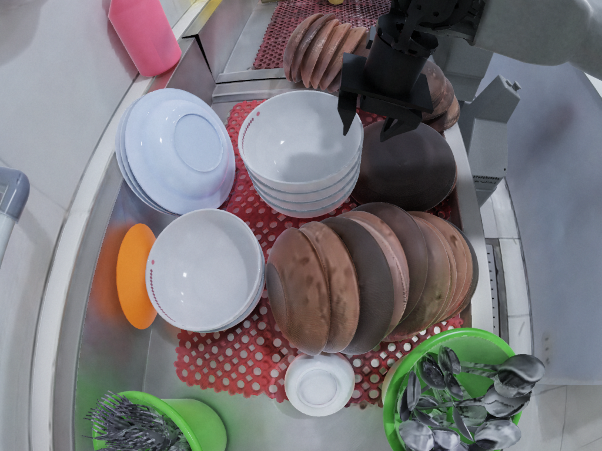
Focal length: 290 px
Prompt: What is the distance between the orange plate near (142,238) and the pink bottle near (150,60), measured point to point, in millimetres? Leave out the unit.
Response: 325

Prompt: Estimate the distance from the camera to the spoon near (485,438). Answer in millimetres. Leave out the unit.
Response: 199

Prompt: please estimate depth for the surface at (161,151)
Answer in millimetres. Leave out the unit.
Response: 380

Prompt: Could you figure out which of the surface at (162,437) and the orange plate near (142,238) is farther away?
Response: orange plate near (142,238)

